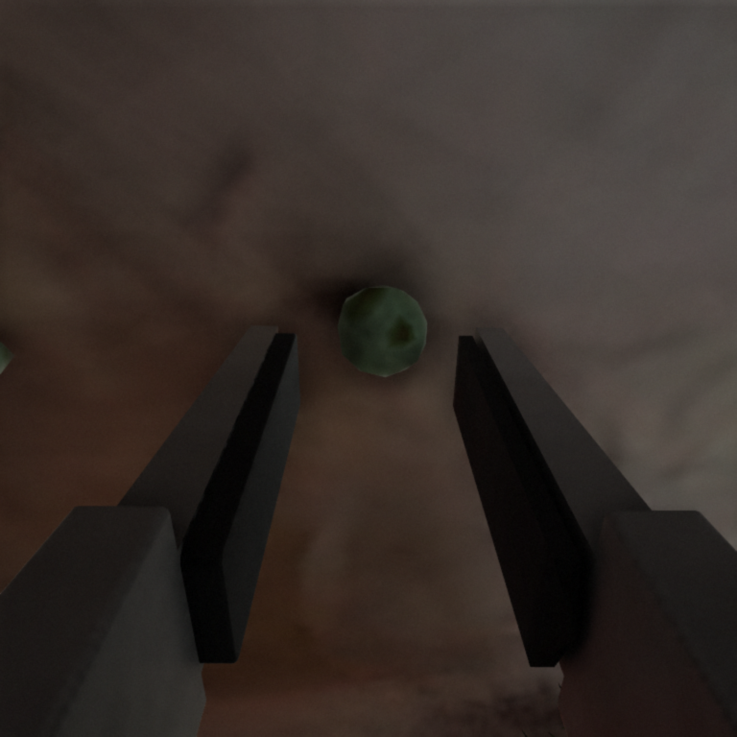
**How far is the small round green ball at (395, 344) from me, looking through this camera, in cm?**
7.2 cm.

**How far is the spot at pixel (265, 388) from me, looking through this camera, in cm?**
6.2 cm.

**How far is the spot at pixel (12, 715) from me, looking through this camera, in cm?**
2.3 cm.

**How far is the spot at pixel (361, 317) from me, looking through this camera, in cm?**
7.2 cm.

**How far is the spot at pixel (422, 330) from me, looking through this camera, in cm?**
7.7 cm.

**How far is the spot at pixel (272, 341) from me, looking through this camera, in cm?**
7.5 cm.

